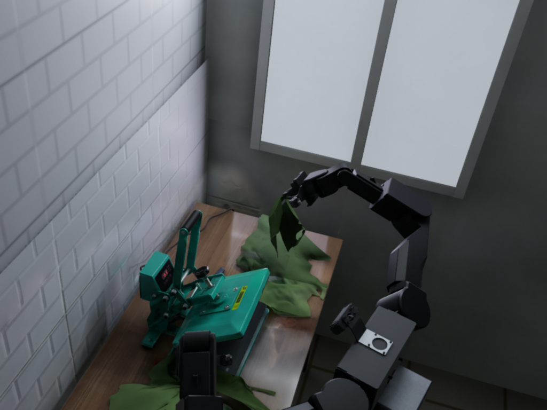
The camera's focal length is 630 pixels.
From the green fabric garment at pixel (237, 385) to the teal heat press at pixel (237, 331) it is 0.20m.
Between the spot at pixel (261, 150) and the spot at pixel (130, 368), the distance is 1.03m.
The spot at pixel (77, 134) is at a depth of 1.59m.
Looking at the spot at pixel (38, 22) and the teal heat press at pixel (237, 331), the one further back is the teal heat press at pixel (237, 331).
